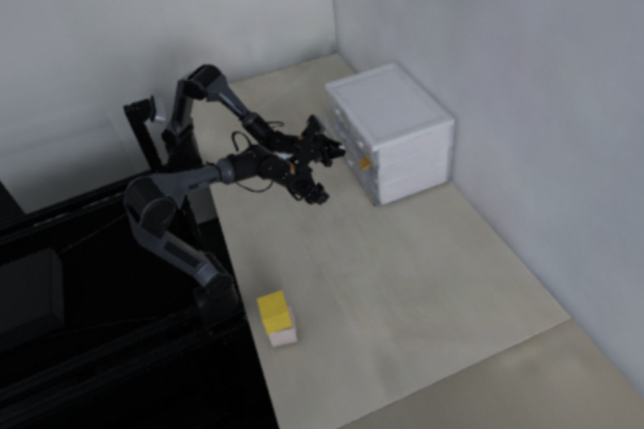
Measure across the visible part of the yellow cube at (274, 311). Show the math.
Actual span ≈ 8.1 cm
Edges: (269, 294), (279, 329)
Apparent span = √((279 - 269)² + (329 - 294)²) = 36 px
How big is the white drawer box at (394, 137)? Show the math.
Actual span ≈ 41.3 cm
Edges: (370, 70), (414, 192)
Apparent span = √((414 - 370)² + (192 - 70)²) = 130 px
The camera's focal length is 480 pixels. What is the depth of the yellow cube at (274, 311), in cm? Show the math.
Depth = focal length × actual span / apparent span = 480 × 8.1 / 36 = 108.0 cm
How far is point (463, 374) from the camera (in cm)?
102.4
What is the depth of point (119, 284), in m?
1.32
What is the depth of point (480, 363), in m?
1.04
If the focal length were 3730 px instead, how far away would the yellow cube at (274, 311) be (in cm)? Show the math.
Depth = focal length × actual span / apparent span = 3730 × 8.1 / 36 = 839.2 cm
